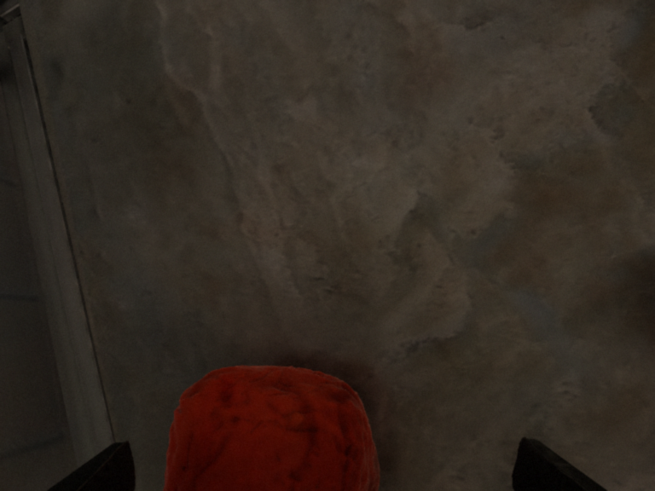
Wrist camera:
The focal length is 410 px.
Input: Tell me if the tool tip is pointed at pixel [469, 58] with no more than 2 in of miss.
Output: No
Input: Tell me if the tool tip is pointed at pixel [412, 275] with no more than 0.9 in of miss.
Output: No
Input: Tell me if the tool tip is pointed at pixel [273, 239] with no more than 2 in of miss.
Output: Yes
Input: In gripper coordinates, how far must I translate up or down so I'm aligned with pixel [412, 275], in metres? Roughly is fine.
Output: It's 0.02 m up in the gripper's frame.
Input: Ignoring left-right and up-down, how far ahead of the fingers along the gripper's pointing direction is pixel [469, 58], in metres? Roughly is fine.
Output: 0.11 m in the pointing direction.
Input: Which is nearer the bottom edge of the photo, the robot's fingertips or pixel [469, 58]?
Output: The robot's fingertips are nearer the bottom of the photo than pixel [469, 58].
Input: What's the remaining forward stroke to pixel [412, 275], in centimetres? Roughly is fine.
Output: Approx. 7 cm.
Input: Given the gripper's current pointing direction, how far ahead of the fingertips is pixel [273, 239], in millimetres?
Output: Approx. 89 mm.
